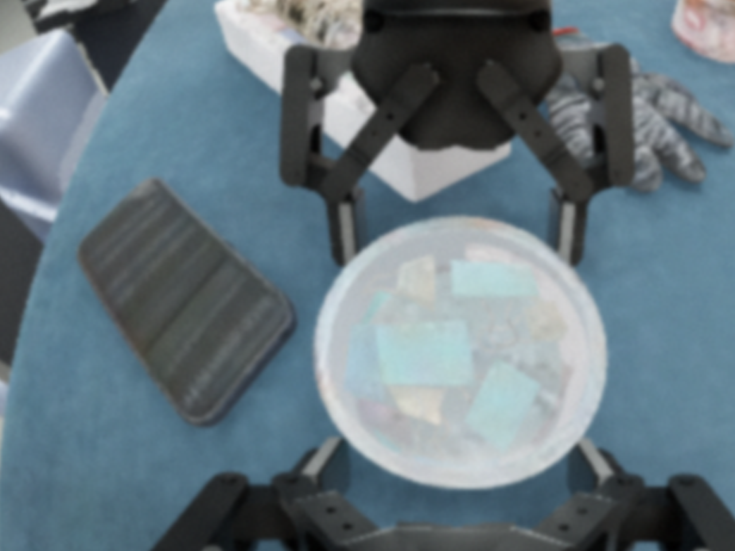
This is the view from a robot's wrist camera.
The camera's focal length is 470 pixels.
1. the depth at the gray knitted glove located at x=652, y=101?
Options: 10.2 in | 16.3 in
10.2 in
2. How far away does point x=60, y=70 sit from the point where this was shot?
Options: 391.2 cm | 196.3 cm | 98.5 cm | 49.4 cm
49.4 cm
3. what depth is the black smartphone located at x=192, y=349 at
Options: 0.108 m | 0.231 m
0.231 m
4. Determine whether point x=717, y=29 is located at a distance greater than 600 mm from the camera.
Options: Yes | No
No
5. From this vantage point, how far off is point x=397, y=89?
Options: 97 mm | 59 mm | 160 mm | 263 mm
160 mm
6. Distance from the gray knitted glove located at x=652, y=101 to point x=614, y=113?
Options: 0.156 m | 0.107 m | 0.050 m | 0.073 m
0.156 m
